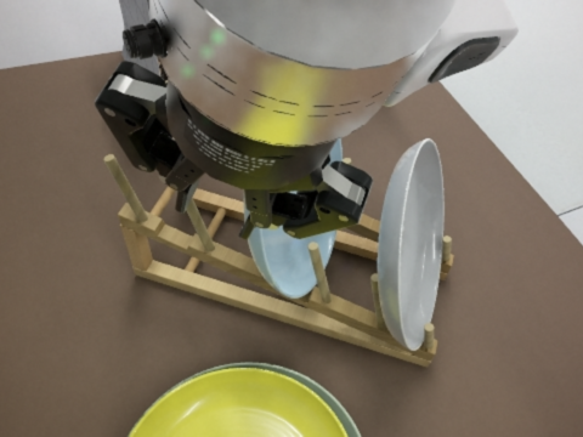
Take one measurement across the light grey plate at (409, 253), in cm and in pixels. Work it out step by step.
Physical span ≈ 15.8 cm
Edges: (404, 345), (416, 143)
Apparent span = sqrt((416 - 404)^2 + (345 - 143)^2) = 202 px
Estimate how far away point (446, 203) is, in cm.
65.9
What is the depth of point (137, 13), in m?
0.626
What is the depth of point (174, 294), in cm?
54.9
